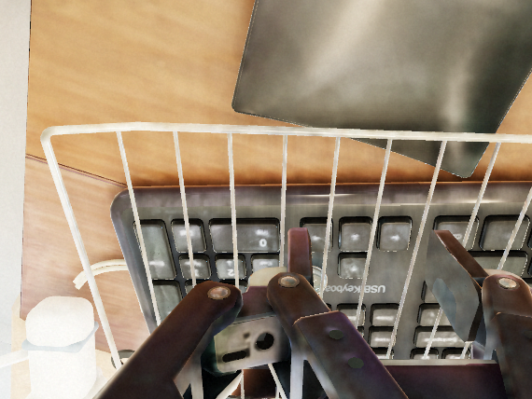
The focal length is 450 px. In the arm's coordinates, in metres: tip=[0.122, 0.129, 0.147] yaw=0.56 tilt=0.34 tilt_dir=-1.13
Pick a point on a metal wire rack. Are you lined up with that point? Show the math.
Metal wire rack: at (473, 137)
Going straight down, the gripper lands at: (353, 163)
Error right in the picture ≈ 0.038 m
Error up in the picture ≈ 0.036 m
Picture right, in the arm's axes = (cos(yaw), sin(yaw)) = (cos(0.56), sin(0.56)) = (0.847, 0.531)
Picture up, in the arm's axes = (-sin(yaw), cos(yaw)) = (-0.531, 0.847)
Move = error right · picture right + error up · picture up = 0.038 · (0.847, 0.531) + 0.036 · (-0.531, 0.847) = (0.013, 0.051) m
Goal = tip + move = (0.122, 0.129) + (0.013, 0.051) = (0.135, 0.180) m
Length of the move = √(0.013² + 0.051²) = 0.053 m
Lined up (within 0.02 m)? 0.053 ≥ 0.02, so no
